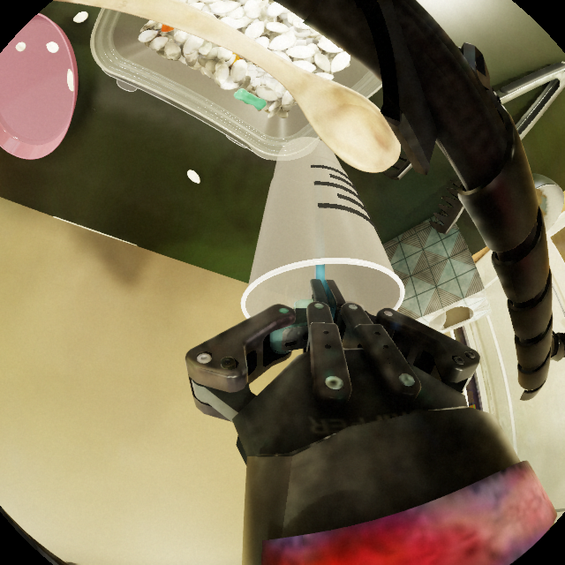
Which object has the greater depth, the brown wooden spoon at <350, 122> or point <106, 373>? point <106, 373>
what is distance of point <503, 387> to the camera about 109.4cm
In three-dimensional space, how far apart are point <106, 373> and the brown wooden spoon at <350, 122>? about 36.6cm
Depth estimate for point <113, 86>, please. about 14.9cm
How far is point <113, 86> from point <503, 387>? about 207.8cm
